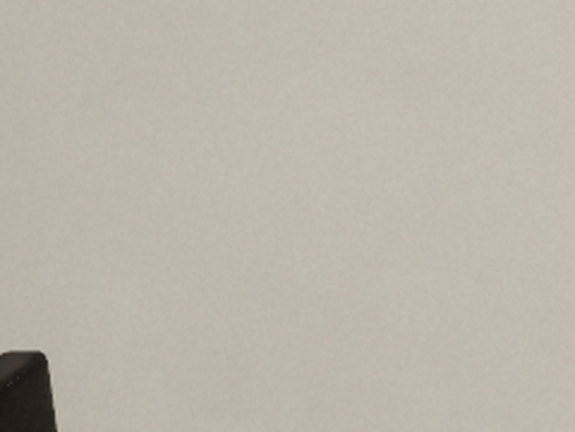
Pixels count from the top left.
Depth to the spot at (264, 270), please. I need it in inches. 11.7 inches.
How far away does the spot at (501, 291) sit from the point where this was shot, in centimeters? 29.5 centimeters.
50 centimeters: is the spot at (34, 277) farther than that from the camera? Nope.
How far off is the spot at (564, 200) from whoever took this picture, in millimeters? 295 millimeters.
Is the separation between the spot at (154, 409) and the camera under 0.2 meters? Nope.
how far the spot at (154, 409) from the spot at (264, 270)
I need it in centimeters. 2.8 centimeters.
